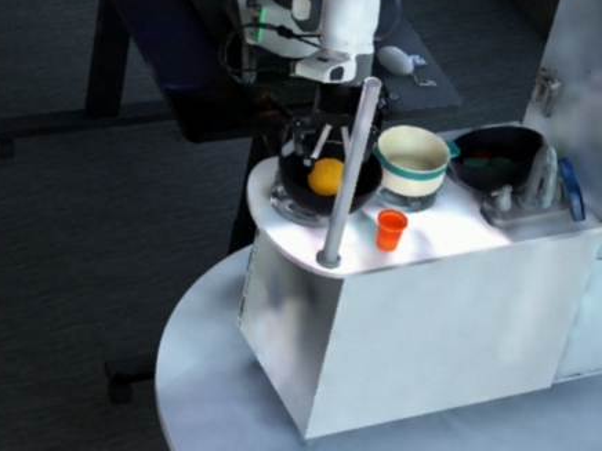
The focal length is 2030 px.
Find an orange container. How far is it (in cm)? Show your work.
Location: (388, 221)
Edges: (379, 248), (397, 211)
Size in pixels = √((397 − 379)² + (248 − 211)²) = 41 px
Physical size ≈ 6.7 cm
Distance from the camera = focal length × physical size / size in pixels = 2030 × 6.7 / 41 = 331.7 cm
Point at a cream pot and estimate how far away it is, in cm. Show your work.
Location: (410, 153)
Edges: (377, 143), (442, 176)
Size in pixels = √((442 − 377)² + (176 − 143)²) = 73 px
Physical size ≈ 12.2 cm
Distance from the camera = focal length × physical size / size in pixels = 2030 × 12.2 / 73 = 339.3 cm
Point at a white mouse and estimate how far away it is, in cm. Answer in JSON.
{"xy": [399, 57], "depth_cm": 421.8}
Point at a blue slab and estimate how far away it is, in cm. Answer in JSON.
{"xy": [570, 181], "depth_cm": 341.9}
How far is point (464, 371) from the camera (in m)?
3.539
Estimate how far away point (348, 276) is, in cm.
324.6
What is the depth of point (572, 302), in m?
3.539
